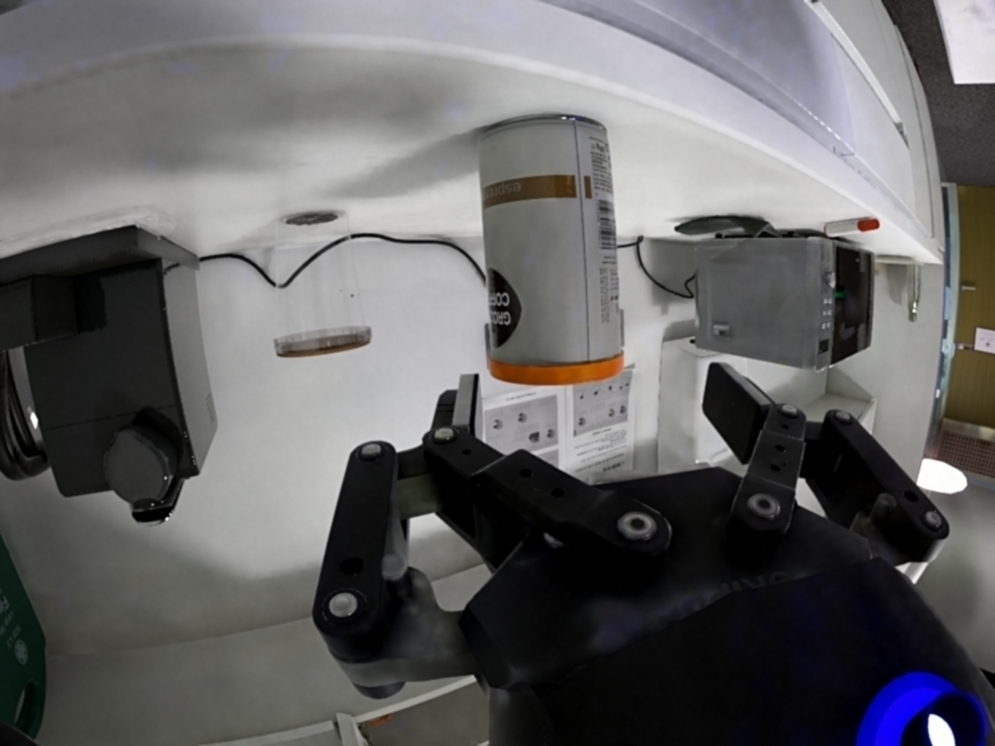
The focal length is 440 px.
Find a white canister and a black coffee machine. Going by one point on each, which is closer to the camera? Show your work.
White canister: at (558, 233), depth ≈ 19.6 cm
Black coffee machine: at (88, 371), depth ≈ 28.7 cm
Comparison: 19.6 < 28.7
Answer: white canister
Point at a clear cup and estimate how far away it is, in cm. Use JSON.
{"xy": [319, 293], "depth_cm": 37.4}
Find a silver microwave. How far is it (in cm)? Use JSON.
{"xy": [830, 308], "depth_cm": 64.6}
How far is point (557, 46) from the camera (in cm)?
13.7
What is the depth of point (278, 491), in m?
0.649
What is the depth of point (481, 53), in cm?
12.5
